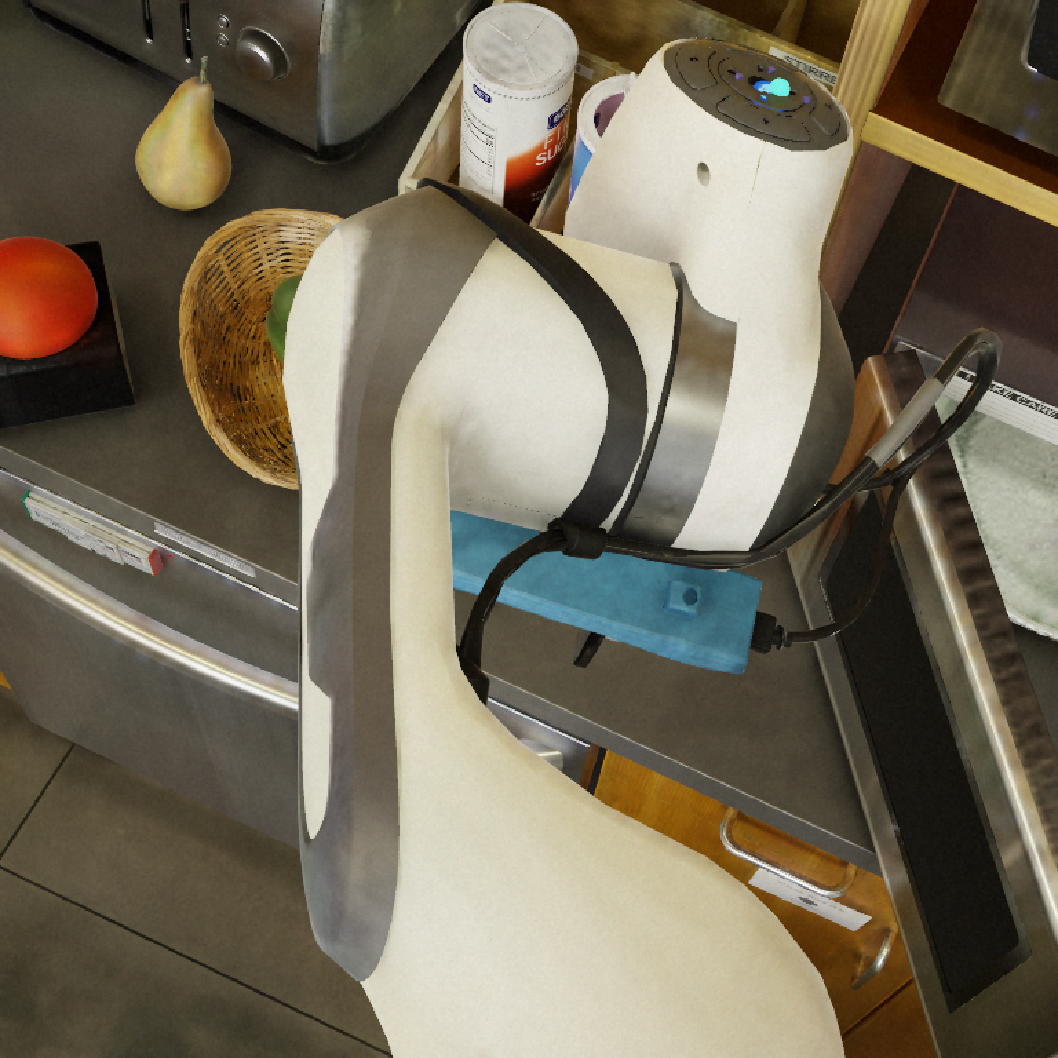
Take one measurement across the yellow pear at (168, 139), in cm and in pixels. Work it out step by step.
True size ≈ 6.1 cm
Opposite edges: (137, 147), (217, 128)
Apparent size = √((217 - 137)² + (147 - 128)²) = 82 px
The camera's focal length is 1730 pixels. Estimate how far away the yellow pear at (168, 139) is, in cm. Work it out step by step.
Depth = focal length × true size / apparent size = 1730 × 6.1 / 82 = 128.7 cm
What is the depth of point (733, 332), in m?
0.547
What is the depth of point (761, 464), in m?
0.545
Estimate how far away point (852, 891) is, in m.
1.308
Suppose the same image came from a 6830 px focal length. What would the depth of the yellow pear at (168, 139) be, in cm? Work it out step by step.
Depth = focal length × true size / apparent size = 6830 × 6.1 / 82 = 508.1 cm
